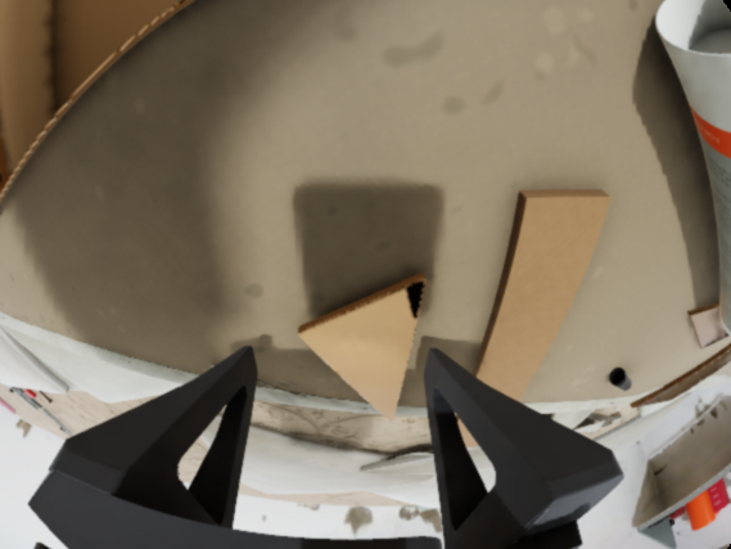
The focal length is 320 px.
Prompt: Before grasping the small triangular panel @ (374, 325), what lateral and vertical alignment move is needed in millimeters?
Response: 13 mm to the right; 8 mm up.

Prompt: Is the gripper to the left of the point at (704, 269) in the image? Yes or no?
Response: Yes.

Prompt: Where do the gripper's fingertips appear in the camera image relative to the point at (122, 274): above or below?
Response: Below.

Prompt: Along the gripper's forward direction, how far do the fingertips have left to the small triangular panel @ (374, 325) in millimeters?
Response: 11 mm.

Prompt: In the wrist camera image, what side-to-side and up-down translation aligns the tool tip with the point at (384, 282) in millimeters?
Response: 15 mm to the right; 27 mm up.

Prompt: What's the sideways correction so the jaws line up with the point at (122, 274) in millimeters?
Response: 90 mm to the left.

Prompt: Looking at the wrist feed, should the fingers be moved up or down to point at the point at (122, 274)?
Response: Up.

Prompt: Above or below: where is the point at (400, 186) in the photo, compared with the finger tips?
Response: Above.

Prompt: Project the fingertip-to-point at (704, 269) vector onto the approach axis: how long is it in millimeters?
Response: 10 mm.

